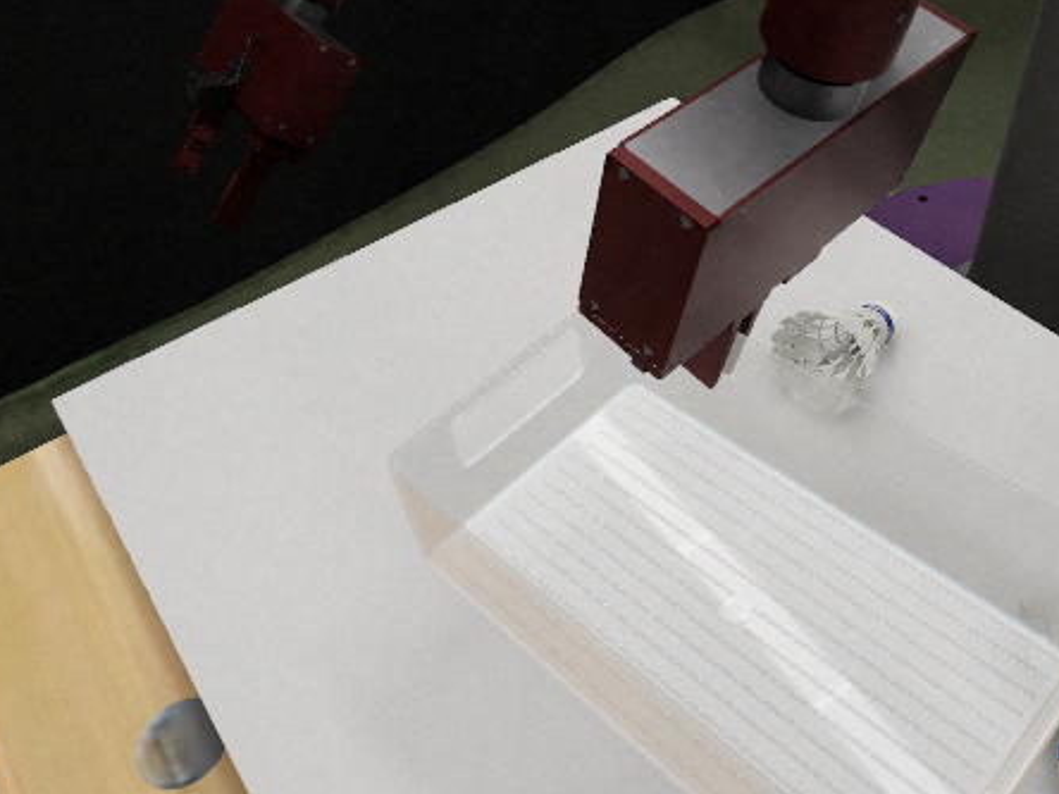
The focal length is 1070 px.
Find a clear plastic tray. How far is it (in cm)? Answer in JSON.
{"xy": [917, 661], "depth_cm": 42.8}
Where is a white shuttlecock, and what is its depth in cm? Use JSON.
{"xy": [876, 320], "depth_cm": 61.8}
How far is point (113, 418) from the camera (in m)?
0.647
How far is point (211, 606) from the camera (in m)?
0.544
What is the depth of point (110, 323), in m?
1.635
